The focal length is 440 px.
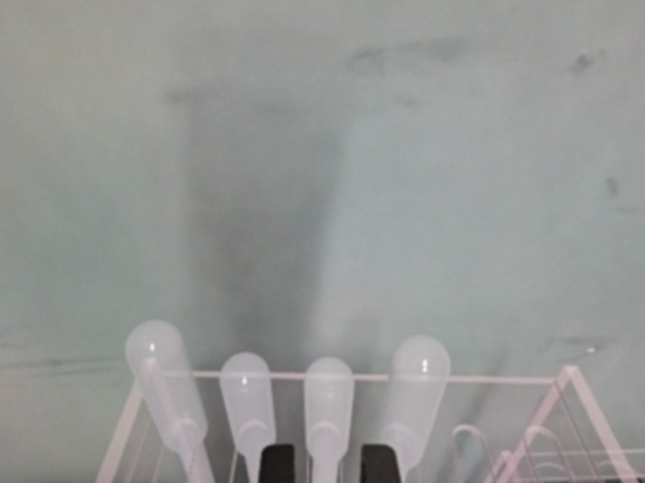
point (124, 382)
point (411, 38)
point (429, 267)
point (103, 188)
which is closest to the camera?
point (411, 38)

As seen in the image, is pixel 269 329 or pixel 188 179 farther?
pixel 269 329

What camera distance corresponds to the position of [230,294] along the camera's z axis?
0.552 ft

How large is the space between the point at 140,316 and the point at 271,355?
0.058 meters

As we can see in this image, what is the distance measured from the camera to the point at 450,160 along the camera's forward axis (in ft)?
0.446

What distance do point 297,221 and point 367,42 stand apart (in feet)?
0.196

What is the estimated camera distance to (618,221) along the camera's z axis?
0.157 m

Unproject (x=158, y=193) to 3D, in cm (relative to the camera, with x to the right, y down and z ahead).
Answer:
(-5.2, -1.5, 13.6)

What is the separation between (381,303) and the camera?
0.177 meters

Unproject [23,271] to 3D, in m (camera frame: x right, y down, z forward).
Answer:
(-0.107, 0.011, 0.154)

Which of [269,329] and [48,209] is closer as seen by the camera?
[48,209]

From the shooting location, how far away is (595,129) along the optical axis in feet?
0.434

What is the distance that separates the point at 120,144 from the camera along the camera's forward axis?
4.92 inches

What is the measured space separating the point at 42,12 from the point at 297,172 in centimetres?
7.5

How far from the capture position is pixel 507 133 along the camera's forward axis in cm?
13.1

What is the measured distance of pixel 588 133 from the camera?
133 mm

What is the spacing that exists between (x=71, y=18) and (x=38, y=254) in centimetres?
8.3
